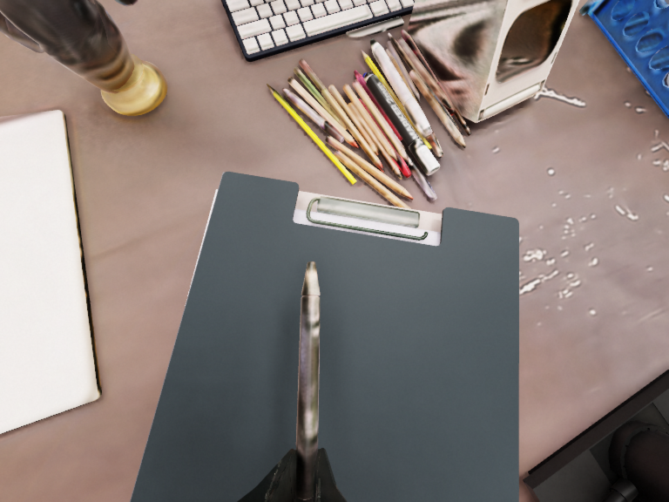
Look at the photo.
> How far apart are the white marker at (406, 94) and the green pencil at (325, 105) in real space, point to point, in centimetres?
Close to 9.9 centimetres.
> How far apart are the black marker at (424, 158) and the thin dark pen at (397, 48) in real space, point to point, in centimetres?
Close to 17.3 centimetres.
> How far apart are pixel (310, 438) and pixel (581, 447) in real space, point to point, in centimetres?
Close to 28.0 centimetres.
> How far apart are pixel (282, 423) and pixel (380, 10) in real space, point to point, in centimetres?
Close to 47.5 centimetres.
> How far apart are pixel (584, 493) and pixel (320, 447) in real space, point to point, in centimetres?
Close to 24.8 centimetres.
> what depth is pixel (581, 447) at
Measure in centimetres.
Pixel (581, 447) sits about 21.1 centimetres away.
